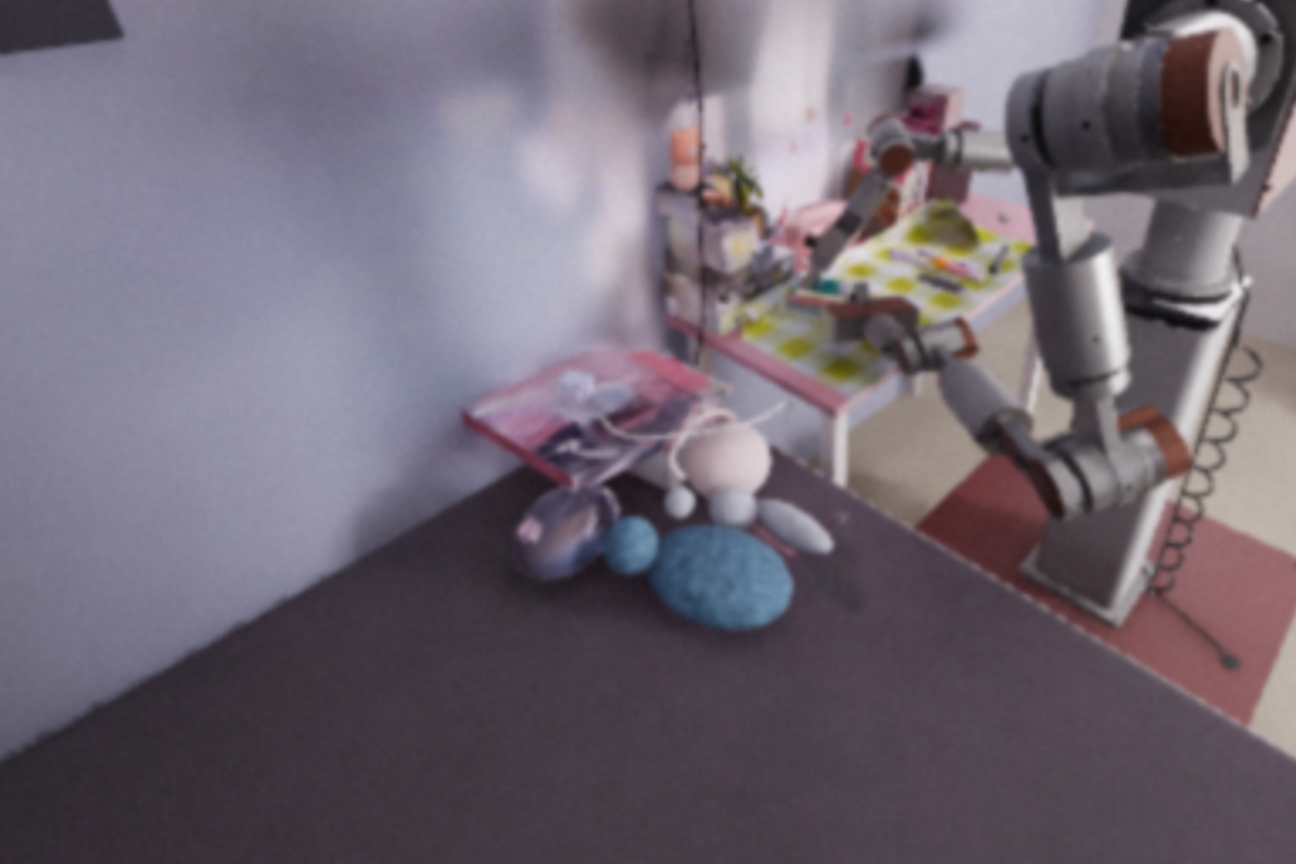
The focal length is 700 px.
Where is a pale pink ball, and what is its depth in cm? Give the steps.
Location: (750, 464)
Edges: (685, 455), (768, 449)
Span in the image = √((768 − 685)² + (455 − 449)²) = 83 px
Actual span ≈ 13.3 cm
Depth = focal length × actual span ÷ span in the image = 700 × 13.3 ÷ 83 = 112.2 cm
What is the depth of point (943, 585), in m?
0.99
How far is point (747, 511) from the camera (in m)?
1.04
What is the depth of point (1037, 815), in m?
0.74
